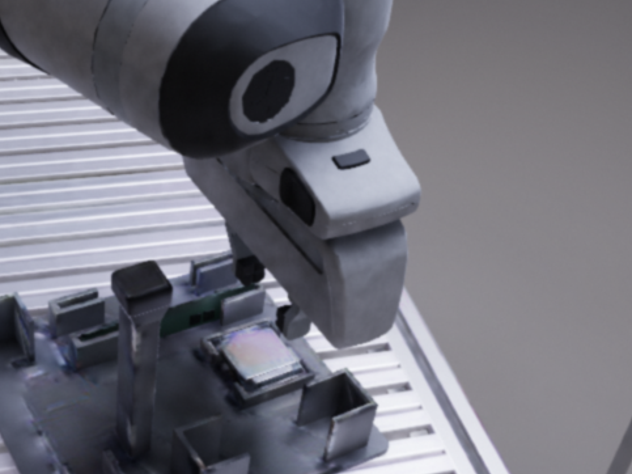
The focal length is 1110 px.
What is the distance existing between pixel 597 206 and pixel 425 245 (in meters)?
0.44

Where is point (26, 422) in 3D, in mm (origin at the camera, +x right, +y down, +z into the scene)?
(-185, 118, 704)

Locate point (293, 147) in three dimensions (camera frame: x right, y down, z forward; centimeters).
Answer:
(-1.2, -4.8, 59.0)

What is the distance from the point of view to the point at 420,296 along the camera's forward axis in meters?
2.13

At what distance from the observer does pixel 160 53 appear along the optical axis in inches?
18.99

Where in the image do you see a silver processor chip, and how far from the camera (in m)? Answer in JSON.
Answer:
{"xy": [270, 354], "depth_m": 0.764}

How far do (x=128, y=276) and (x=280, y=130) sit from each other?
14.5cm

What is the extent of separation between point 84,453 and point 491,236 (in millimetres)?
1700

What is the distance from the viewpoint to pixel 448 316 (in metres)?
2.10

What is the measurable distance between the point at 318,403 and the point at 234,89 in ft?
0.97

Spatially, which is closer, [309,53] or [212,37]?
[212,37]

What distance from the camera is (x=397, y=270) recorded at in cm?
61.2

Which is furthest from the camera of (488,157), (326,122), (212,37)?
(488,157)

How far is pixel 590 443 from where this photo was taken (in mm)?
1893

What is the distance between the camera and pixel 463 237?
2.29m

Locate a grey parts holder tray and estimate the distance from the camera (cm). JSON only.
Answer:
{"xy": [161, 411], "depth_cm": 72.6}

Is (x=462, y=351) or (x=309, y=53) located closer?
(x=309, y=53)

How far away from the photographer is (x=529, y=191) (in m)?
2.45

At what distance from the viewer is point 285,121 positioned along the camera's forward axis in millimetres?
530

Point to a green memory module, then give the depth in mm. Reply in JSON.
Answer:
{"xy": [208, 304], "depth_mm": 786}
